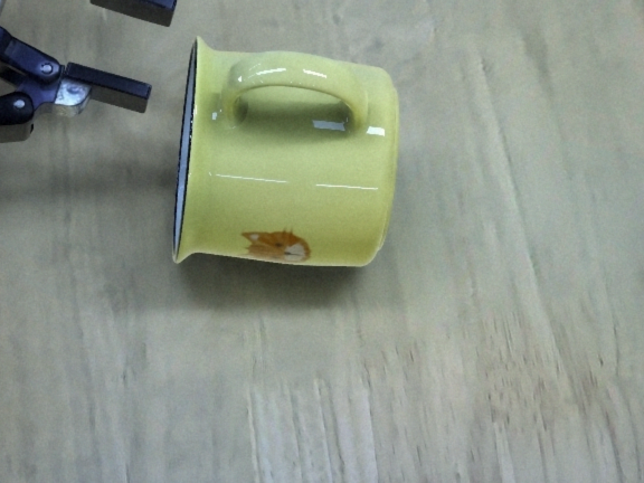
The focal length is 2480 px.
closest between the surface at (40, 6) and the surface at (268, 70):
surface at (268, 70)
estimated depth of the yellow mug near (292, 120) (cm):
101.0
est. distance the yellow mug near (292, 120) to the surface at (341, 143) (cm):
2.2
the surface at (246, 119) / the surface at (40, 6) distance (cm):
18.6
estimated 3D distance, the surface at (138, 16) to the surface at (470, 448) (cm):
23.3
